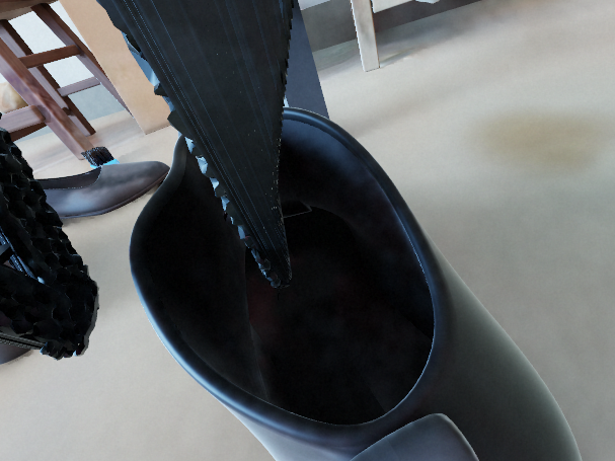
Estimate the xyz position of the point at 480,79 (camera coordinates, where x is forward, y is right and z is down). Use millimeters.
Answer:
(433, 248, -211)

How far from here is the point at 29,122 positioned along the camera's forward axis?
2.376ft

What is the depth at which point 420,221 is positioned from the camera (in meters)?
0.240

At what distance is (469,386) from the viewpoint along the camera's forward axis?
1.96 inches

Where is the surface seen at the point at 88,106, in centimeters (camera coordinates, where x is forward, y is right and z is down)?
(128.7, -81.3, -46.5)

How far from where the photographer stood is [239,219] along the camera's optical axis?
0.055m

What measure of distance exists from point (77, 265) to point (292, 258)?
14.9 centimetres

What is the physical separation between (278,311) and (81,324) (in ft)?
0.382

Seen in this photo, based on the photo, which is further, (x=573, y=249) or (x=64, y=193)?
(x=64, y=193)

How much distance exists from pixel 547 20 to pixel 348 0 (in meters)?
0.612

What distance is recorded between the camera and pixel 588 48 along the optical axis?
1.332 feet

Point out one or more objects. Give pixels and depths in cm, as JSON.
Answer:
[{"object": "black pump shoe", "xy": [88, 191], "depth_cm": 44.6}]

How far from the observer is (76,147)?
0.759 m

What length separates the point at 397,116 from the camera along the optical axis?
42.0 centimetres

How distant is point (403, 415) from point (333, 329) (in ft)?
0.384

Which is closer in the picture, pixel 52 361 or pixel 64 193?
pixel 52 361

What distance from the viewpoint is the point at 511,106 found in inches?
13.44

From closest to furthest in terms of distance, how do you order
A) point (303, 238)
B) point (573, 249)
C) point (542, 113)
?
point (573, 249), point (303, 238), point (542, 113)
